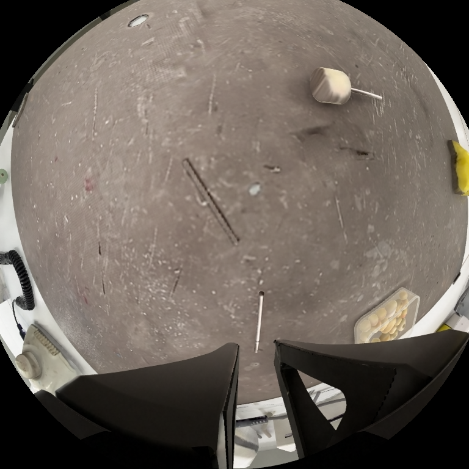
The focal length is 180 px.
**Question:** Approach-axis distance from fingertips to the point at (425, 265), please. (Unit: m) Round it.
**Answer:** 0.01m

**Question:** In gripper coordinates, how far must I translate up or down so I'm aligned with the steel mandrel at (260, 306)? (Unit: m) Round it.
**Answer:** 0.02m up

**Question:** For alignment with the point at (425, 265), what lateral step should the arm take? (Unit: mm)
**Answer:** 158mm right

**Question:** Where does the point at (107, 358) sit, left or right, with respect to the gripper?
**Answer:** left

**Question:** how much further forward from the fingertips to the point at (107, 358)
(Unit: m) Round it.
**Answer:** 0.04m

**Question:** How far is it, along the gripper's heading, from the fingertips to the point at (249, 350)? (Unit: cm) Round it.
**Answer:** 3cm

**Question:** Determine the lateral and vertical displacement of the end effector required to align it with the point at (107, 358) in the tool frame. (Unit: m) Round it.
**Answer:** 0.13m left, 0.05m down

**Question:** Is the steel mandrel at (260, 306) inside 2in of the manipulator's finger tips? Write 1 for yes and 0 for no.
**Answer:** 1

